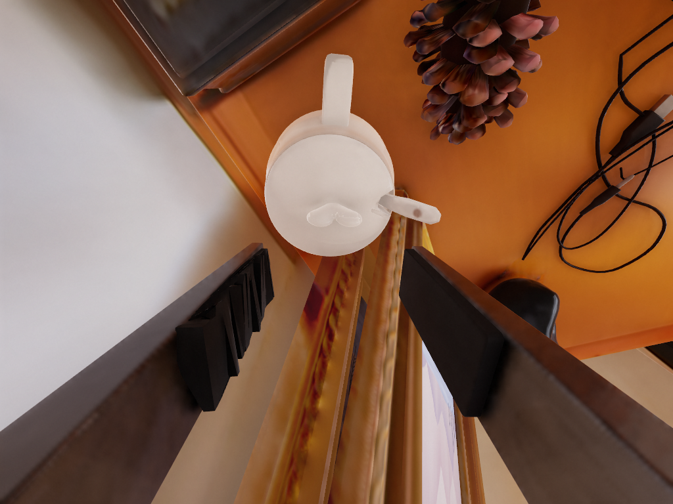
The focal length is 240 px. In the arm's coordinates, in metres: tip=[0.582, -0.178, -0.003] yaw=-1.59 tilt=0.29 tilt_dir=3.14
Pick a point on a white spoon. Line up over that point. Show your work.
White spoon: at (428, 212)
Where the gripper would land: (336, 220)
Error right in the image ~ 0.046 m
Error up in the image ~ 0.005 m
Image right, in the arm's axes = (cos(yaw), sin(yaw)) = (cos(-1.59), sin(-1.59)) = (-0.019, -1.000)
Image up, in the arm's axes = (-sin(yaw), cos(yaw)) = (1.000, -0.019)
Move = error right * image right + error up * image up = 0.046 * (-0.019, -1.000) + 0.005 * (1.000, -0.019) = (0.004, -0.046) m
New position = tip + move = (0.582, -0.178) + (0.004, -0.046) = (0.586, -0.224) m
Distance to move = sqrt(0.004**2 + (-0.046)**2) = 0.046 m
Lined up to begin with (within 0.02 m)? 0.046 >= 0.02, so no
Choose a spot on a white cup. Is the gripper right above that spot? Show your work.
White cup: at (353, 125)
Where the gripper would land: (336, 220)
Error right in the image ~ 0.009 m
Error up in the image ~ 0.037 m
Image right, in the arm's axes = (cos(yaw), sin(yaw)) = (cos(-1.59), sin(-1.59)) = (-0.019, -1.000)
Image up, in the arm's axes = (-sin(yaw), cos(yaw)) = (1.000, -0.019)
Move = error right * image right + error up * image up = 0.009 * (-0.019, -1.000) + 0.037 * (1.000, -0.019) = (0.037, -0.010) m
New position = tip + move = (0.582, -0.178) + (0.037, -0.010) = (0.619, -0.188) m
Distance to move = sqrt(0.037**2 + (-0.010)**2) = 0.038 m
Lined up (within 0.02 m)? 0.038 >= 0.02, so no
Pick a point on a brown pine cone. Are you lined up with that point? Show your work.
Brown pine cone: at (457, 79)
Where the gripper would land: (336, 220)
Error right in the image ~ 0.062 m
Error up in the image ~ 0.059 m
Image right, in the arm's axes = (cos(yaw), sin(yaw)) = (cos(-1.59), sin(-1.59)) = (-0.019, -1.000)
Image up, in the arm's axes = (-sin(yaw), cos(yaw)) = (1.000, -0.019)
Move = error right * image right + error up * image up = 0.062 * (-0.019, -1.000) + 0.059 * (1.000, -0.019) = (0.058, -0.063) m
New position = tip + move = (0.582, -0.178) + (0.058, -0.063) = (0.640, -0.241) m
Distance to move = sqrt(0.058**2 + (-0.063)**2) = 0.086 m
Lined up (within 0.02 m)? 0.086 >= 0.02, so no
